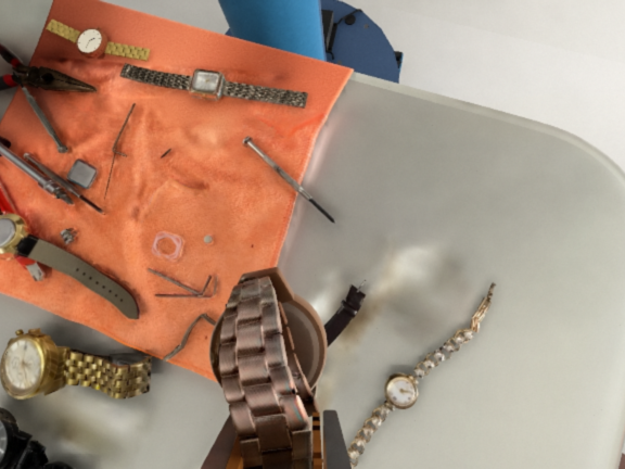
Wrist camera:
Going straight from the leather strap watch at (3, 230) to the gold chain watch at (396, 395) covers 32.4 centimeters.
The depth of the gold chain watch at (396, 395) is 21.7 centimeters.
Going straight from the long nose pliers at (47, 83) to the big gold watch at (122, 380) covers 26.2 centimeters.
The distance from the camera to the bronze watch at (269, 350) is 7.7 centimeters.
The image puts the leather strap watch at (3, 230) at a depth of 24.2 centimeters.
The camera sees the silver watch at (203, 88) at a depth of 25.9 centimeters.
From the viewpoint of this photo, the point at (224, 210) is 25.1 centimeters away.
